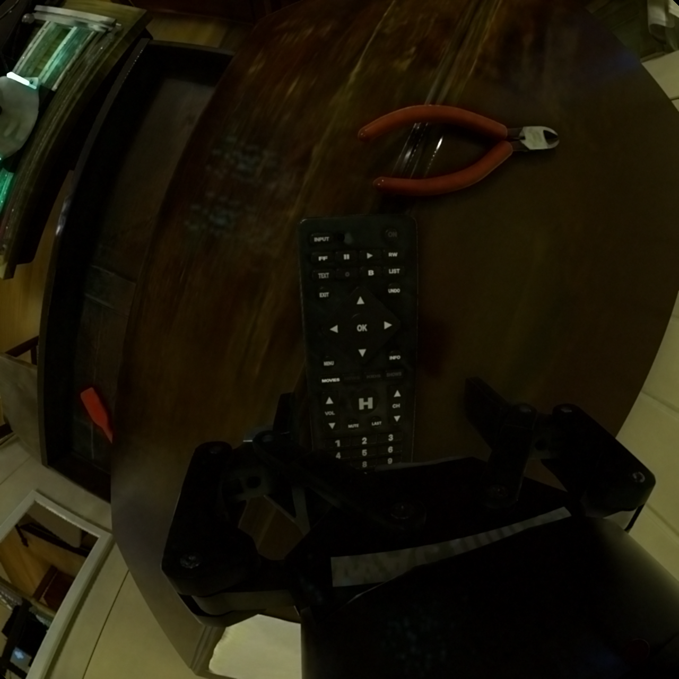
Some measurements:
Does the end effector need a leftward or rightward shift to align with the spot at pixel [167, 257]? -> left
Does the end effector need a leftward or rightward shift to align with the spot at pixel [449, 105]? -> right
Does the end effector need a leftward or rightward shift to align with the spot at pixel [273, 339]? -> left
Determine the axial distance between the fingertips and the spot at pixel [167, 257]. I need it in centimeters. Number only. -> 18.6
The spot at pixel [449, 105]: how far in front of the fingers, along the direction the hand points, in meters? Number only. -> 0.013
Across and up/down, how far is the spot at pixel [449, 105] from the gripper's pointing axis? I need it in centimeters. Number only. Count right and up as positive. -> (4.1, 16.1)
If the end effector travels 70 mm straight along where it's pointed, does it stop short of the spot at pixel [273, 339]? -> no
